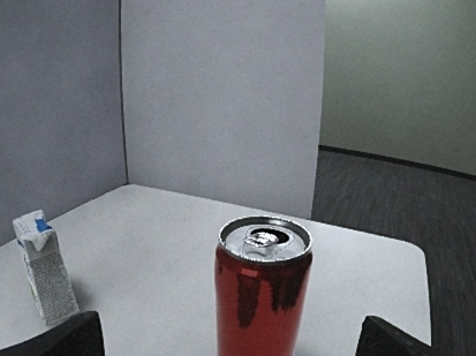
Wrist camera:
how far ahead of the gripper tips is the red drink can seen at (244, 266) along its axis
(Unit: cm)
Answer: Close to 5.4 centimeters.
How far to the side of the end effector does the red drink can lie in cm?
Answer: 0.6 centimeters to the right.
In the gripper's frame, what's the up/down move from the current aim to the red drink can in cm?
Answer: The red drink can is 1.0 centimeters up.
